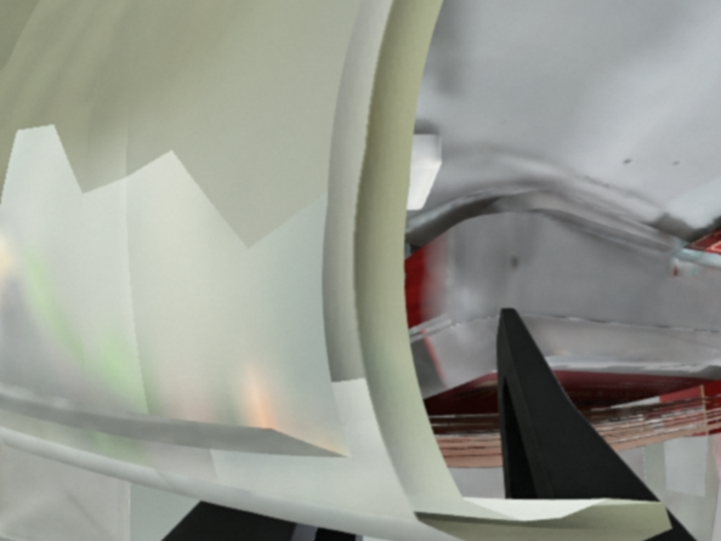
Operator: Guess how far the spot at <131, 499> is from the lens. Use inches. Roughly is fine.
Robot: approx. 41 in
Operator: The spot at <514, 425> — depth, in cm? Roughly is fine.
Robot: approx. 9 cm
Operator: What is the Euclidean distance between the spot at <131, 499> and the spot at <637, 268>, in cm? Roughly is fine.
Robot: approx. 129 cm
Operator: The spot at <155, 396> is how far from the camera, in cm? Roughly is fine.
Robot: approx. 3 cm
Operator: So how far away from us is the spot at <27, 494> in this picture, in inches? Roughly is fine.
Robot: approx. 4 in
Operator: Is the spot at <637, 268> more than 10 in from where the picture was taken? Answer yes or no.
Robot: no
